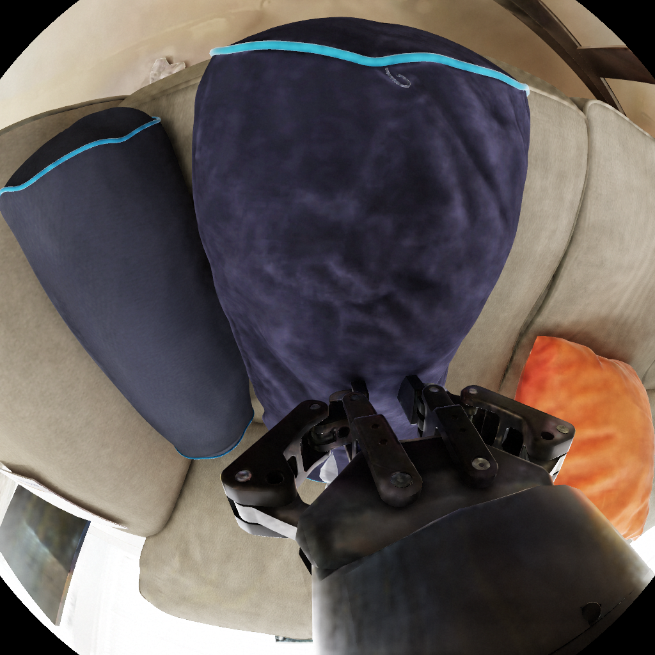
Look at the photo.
1. For the log: distance between the dark blue bolster pillow at 322,293 and the spot at pixel 222,465? Don't use digits.
four hundred forty-five millimetres
2. How far does the camera sit from the dark blue bolster pillow at 322,293? Don't use digits.
one hundred seven millimetres
3. From this vantage point, how far off is the spot at pixel 156,285? Don't use digits.
one hundred eighty-five millimetres
4. Nearer to camera: the spot at pixel 419,321, or the spot at pixel 222,465?
the spot at pixel 419,321
